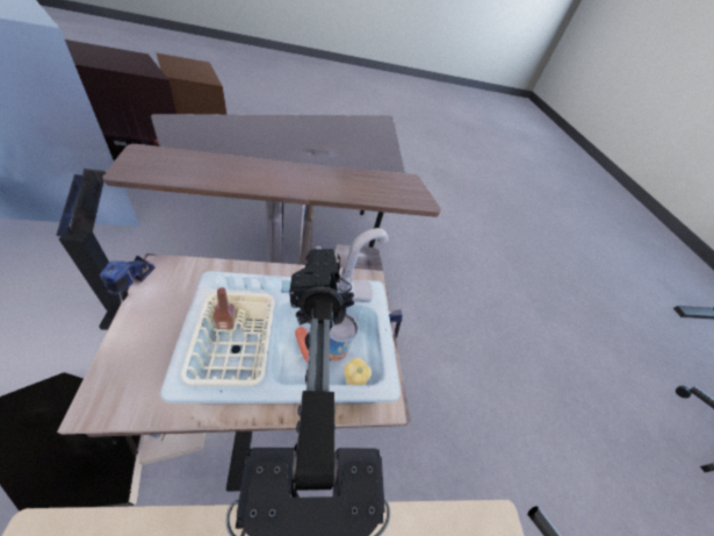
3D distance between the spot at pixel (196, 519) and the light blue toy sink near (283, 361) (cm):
26.5
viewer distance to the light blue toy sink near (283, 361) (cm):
63.3
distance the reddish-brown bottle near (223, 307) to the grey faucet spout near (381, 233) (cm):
32.2
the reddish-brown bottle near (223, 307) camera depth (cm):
58.3
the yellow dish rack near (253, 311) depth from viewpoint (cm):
64.7
